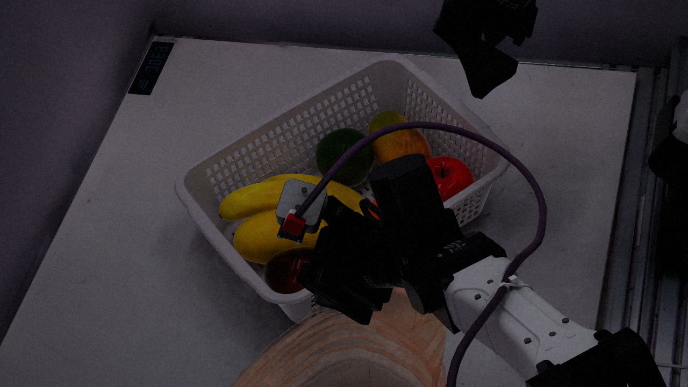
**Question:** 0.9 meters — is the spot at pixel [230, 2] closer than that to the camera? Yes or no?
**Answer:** no

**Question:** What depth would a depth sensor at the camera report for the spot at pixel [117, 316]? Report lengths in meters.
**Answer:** 1.63

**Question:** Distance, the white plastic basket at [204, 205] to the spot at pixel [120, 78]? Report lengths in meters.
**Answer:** 0.37

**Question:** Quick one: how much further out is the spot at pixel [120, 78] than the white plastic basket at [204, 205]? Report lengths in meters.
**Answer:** 0.28

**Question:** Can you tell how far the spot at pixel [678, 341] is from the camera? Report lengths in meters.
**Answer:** 1.52

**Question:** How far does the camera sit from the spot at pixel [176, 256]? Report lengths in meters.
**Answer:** 1.68

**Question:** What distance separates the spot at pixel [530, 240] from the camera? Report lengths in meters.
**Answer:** 1.62

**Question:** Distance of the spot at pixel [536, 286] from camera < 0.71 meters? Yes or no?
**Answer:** no

